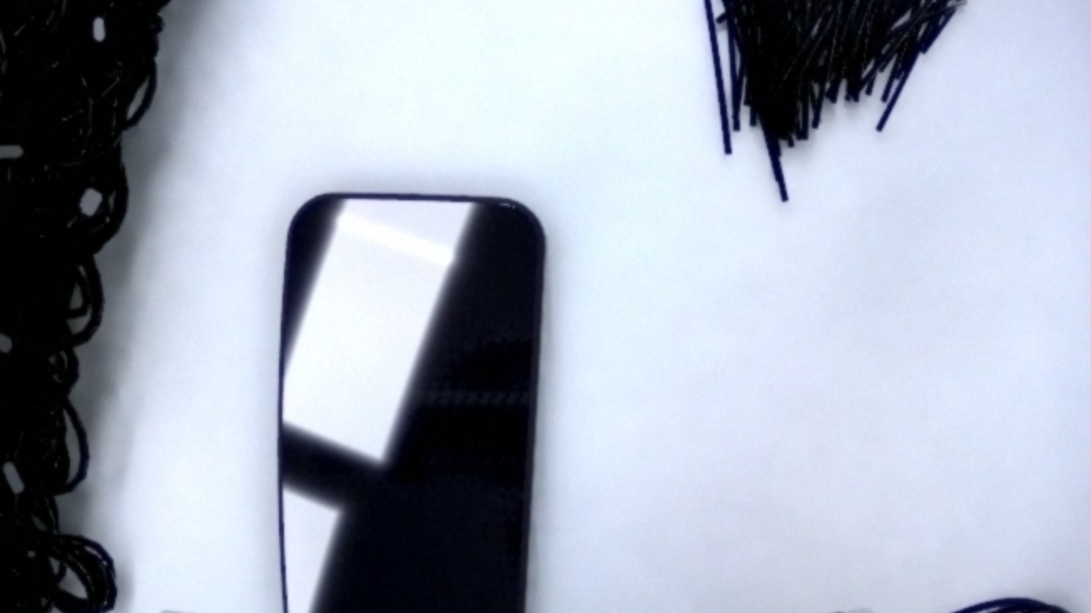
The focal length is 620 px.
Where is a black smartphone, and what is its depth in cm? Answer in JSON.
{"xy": [386, 343], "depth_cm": 15.8}
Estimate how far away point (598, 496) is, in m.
0.171
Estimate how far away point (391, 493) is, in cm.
15.9
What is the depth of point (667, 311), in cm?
17.0
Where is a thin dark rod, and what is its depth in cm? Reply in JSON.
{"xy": [709, 10], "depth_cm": 16.7}
